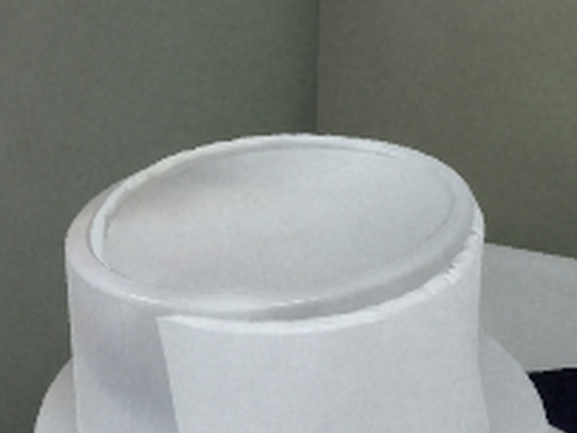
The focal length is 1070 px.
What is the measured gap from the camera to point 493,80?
836 millimetres

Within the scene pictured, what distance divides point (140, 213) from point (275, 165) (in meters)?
0.024

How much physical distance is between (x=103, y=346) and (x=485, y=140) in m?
0.764

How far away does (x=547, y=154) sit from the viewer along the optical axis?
846 millimetres

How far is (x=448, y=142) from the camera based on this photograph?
872 millimetres

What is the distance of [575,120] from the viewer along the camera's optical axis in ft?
2.712

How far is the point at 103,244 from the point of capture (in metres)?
0.128

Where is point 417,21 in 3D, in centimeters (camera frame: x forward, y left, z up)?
(83.7, -10.1, 15.3)

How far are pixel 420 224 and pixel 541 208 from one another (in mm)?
759

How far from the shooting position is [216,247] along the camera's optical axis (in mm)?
132

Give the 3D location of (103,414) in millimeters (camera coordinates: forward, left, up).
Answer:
(126, 22, -23)

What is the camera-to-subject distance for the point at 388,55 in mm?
857

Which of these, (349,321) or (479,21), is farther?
(479,21)

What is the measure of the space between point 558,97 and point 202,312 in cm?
75.0

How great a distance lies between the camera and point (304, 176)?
0.150m

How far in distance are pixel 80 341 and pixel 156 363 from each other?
1.3cm

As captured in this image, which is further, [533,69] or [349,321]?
[533,69]

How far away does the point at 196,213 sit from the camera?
141mm

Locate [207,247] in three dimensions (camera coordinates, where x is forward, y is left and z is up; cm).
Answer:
(13.2, 1.0, -0.4)
